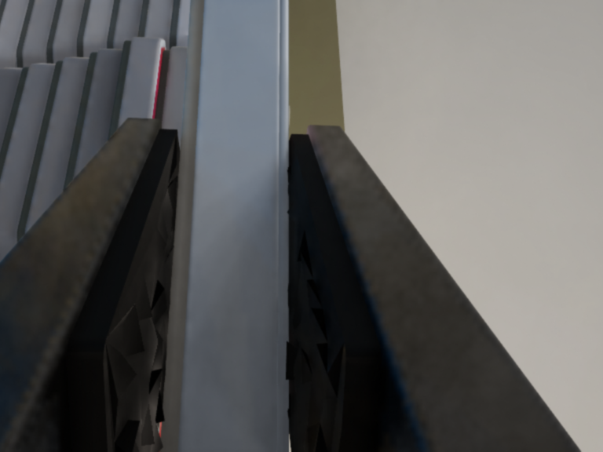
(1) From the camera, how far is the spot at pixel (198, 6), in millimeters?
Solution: Depth: 77 millimeters.
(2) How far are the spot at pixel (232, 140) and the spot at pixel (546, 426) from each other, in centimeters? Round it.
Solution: 5 centimeters or so.
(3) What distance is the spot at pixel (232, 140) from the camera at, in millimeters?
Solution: It's 69 millimeters away.
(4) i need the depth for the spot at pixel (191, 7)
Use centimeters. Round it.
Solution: Approximately 8 centimeters.
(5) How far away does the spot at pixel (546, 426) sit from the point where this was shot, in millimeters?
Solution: It's about 29 millimeters away.
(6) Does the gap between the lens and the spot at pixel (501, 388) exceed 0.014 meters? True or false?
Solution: true
